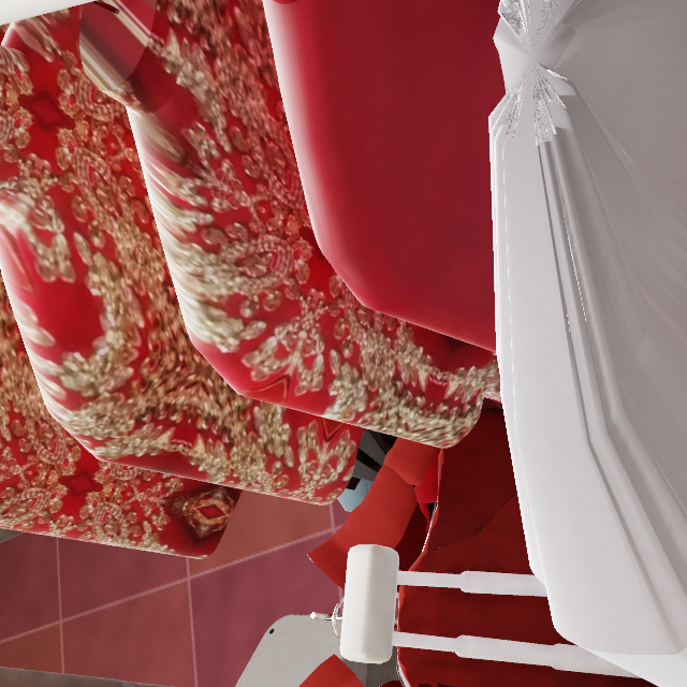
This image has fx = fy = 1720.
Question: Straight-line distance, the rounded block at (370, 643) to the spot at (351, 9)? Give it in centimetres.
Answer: 51 cm

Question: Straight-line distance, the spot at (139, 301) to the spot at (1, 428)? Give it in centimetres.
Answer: 18 cm

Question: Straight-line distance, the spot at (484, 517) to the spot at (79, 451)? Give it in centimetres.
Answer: 38 cm

